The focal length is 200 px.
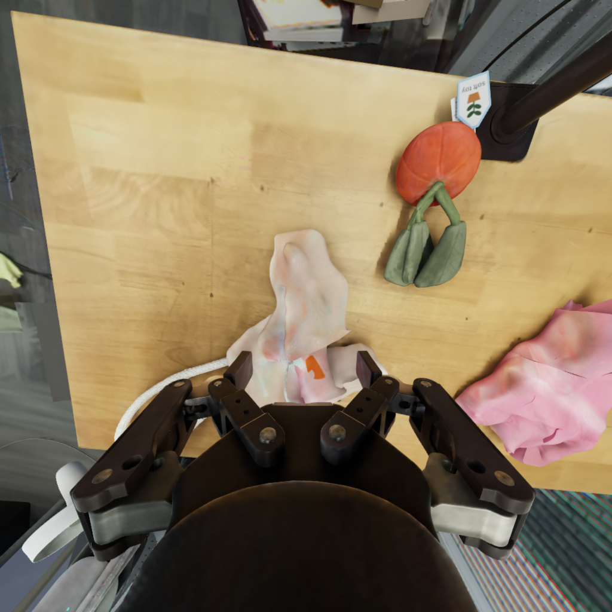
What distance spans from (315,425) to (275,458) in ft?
0.074

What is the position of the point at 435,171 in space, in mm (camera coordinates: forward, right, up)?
(204, 134, 140)

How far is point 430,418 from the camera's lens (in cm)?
9.4

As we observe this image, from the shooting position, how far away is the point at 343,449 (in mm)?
65

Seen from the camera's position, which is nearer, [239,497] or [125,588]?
[239,497]

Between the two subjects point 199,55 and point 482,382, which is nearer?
point 199,55

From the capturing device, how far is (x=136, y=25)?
0.914 m

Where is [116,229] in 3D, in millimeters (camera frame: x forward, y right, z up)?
(269, -259, 104)

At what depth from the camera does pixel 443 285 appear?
28.7cm

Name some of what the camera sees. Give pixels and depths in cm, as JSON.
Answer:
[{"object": "red plush toy", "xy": [428, 154], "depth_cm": 20.1}, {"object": "white rope", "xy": [186, 373], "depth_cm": 30.1}]

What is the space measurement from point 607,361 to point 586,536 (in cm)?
104.1

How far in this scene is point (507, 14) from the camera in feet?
1.980

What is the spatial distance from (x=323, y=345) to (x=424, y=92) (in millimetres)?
327

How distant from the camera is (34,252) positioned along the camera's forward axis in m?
1.124

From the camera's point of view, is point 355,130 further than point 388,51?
No

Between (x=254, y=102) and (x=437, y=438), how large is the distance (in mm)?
363

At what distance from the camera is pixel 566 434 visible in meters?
0.264

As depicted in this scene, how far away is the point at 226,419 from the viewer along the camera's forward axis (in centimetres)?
9.2
